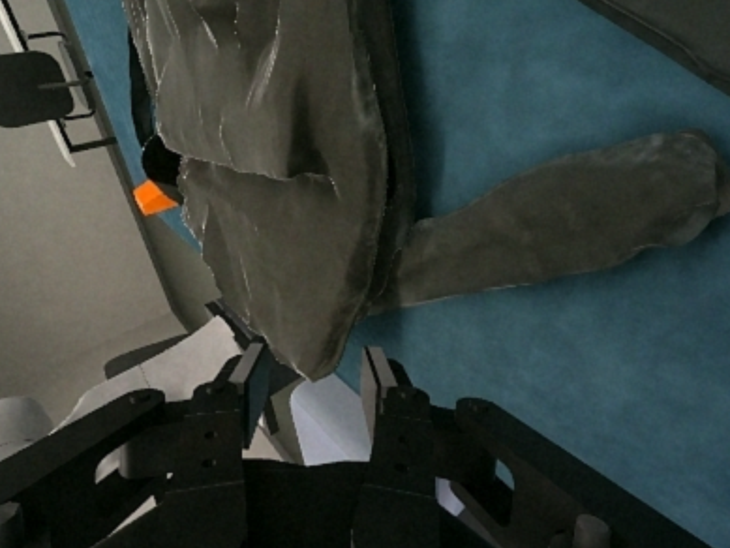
> Please tell me the depth of the dark grey backpack at column 252, row 74 as seen from the camera. Report lengths in cm.
That's 20.3 cm.
> distance camera point column 393, row 226
Report lengths in cm.
Around 20.1 cm.
> Estimate the depth separation of point column 181, row 124 relative to point column 94, row 413. Report lengths in cm.
That's about 20.2 cm.
> Let me know whether point column 507, row 205 is farther from the camera than 30 cm.
no
> I'd like the distance from the camera to point column 278, row 156. Report lengths in cm.
Its depth is about 18.0 cm.
> I'd like the distance from the camera to point column 233, row 344. Report lengths in cm.
It's roughly 60.2 cm from the lens.
> Is point column 102, row 485 at less than 5 cm from the camera?
no
> Distance, point column 507, row 205 to the dark grey backpack at column 252, row 74 (cm)?
They're about 15.1 cm apart.
